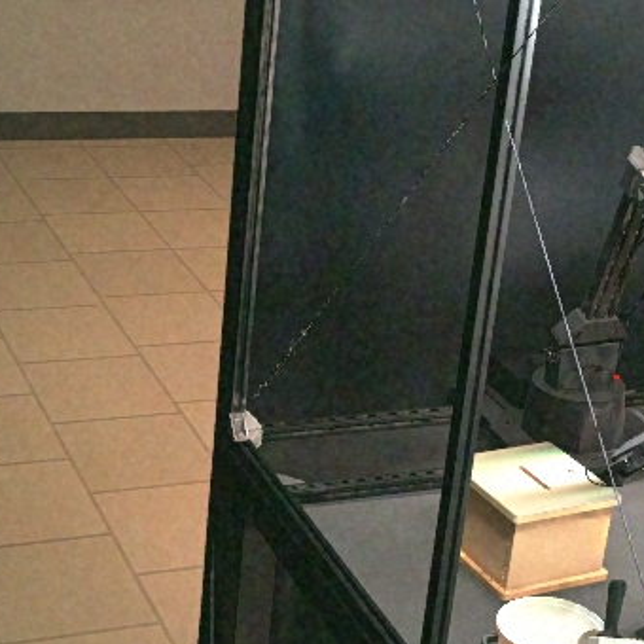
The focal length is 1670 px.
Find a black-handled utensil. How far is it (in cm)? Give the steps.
Location: (614, 614)
Endpoints: (609, 638), (614, 579)
Apparent span = sqrt((614 - 609)**2 + (638 - 579)**2) = 59 px
Actual span ~ 5.5 cm
Distance = focal length * actual span / apparent span = 1670 * 5.5 / 59 = 155.7 cm
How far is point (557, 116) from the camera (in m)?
2.268
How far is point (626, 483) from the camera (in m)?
2.179
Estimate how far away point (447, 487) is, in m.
1.588
